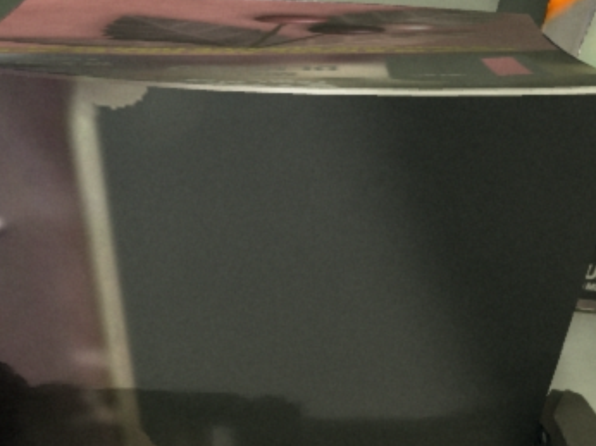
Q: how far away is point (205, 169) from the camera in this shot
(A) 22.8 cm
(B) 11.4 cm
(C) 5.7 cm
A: B
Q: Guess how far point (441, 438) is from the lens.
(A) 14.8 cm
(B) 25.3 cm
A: A
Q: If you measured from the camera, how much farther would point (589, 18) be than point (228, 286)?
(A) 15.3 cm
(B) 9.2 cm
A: A
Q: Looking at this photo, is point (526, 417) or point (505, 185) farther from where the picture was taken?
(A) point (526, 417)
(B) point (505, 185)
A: A
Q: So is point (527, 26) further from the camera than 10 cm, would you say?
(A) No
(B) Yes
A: B
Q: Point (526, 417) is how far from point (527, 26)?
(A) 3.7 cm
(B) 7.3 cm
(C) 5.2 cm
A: B
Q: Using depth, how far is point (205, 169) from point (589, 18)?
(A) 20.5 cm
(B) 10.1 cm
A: A
